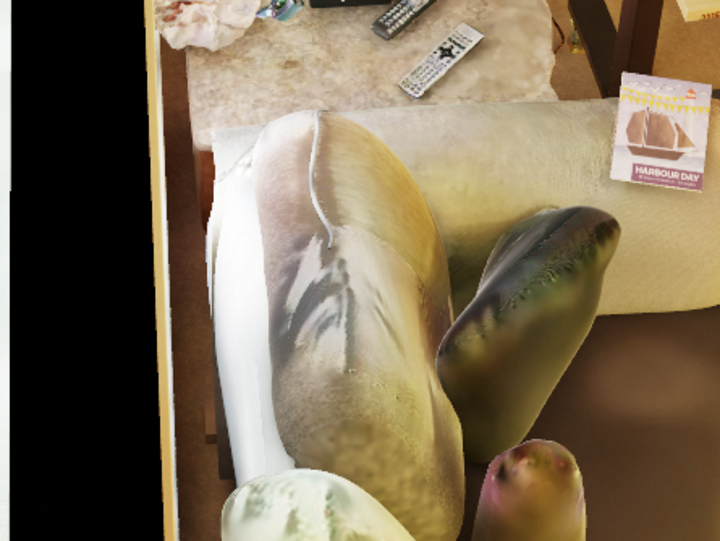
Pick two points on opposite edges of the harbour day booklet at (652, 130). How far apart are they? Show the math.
Real size ≈ 15.3 cm
Opposite edges: (616, 126), (706, 137)
Apparent size = √((706 - 616)² + (137 - 126)²) = 91 px
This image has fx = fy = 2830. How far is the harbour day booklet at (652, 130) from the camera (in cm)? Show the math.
Distance = focal length · real size / apparent size = 2830 · 15.3 / 91 = 475.8 cm
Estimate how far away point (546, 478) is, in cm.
425.9
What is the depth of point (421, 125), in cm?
474.5
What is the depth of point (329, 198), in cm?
446.7
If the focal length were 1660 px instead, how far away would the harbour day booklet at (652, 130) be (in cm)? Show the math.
Distance = focal length · real size / apparent size = 1660 · 15.3 / 91 = 279.1 cm
